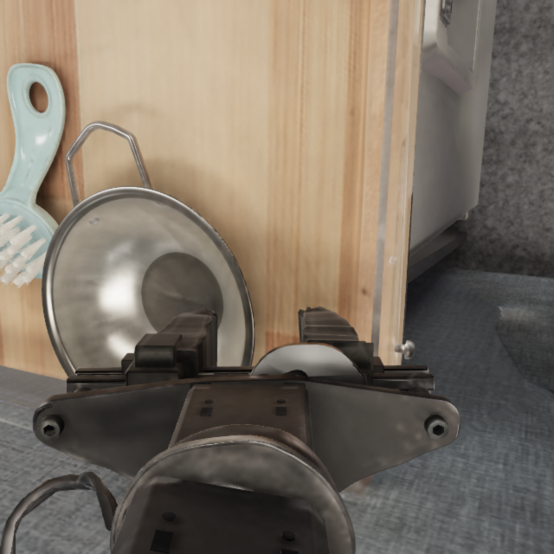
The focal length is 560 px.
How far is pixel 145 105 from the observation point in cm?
23.3

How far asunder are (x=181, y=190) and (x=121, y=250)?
38 millimetres

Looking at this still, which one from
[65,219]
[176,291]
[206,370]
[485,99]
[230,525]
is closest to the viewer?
[230,525]

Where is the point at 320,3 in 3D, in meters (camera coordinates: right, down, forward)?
(0.015, -0.095, 0.196)

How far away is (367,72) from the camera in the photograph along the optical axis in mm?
193

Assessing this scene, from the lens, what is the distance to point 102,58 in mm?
238

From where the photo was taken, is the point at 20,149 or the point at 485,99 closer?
the point at 20,149

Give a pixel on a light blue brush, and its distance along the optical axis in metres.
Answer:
[34,227], 0.247 metres

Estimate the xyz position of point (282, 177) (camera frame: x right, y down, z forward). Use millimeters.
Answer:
(2, -38, 214)

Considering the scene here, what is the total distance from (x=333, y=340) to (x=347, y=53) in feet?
0.343

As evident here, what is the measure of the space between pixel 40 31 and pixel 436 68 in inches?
8.52

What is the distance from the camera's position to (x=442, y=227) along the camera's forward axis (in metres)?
0.460

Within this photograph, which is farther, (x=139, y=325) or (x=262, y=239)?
(x=139, y=325)

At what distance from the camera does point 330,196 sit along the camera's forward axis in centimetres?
20.7

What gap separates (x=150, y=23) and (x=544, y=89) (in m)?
0.618

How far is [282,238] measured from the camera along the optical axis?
0.218 metres

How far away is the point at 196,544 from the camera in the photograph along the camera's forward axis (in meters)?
0.074

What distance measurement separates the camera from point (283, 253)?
21.9cm
